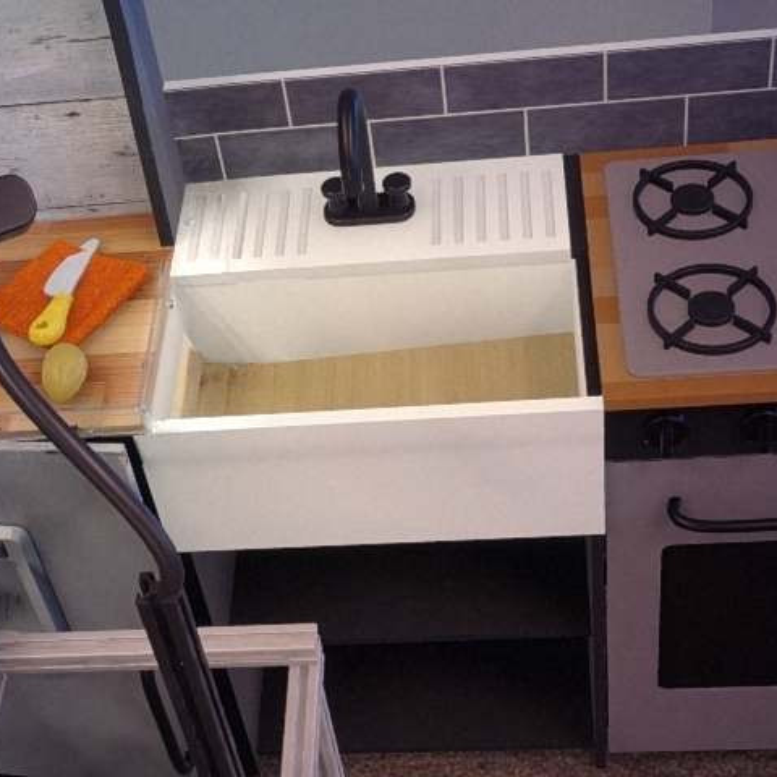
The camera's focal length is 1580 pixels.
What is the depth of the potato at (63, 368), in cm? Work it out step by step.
True span ≈ 4.3 cm
Endpoints: (54, 397), (72, 344)
Span in pixels = √((72 - 54)² + (397 - 344)²) = 56 px
Depth = focal length × true span / span in pixels = 1580 × 4.3 / 56 = 121.3 cm
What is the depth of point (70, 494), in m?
1.197
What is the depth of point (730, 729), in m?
1.428
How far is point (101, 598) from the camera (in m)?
1.292
